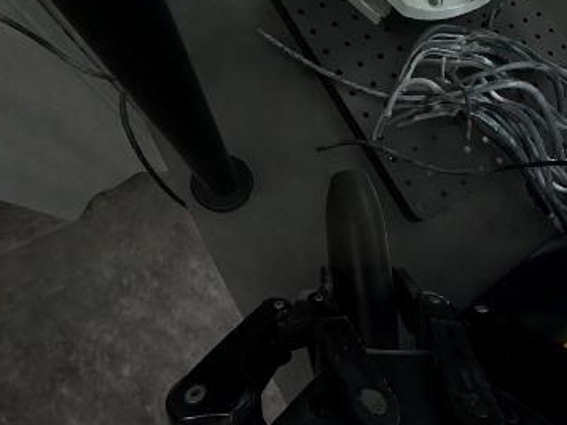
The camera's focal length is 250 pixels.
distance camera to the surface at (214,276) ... 104.7 cm
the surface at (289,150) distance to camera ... 24.0 cm
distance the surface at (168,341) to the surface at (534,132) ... 115.2 cm
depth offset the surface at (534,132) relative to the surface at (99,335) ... -79.2 cm
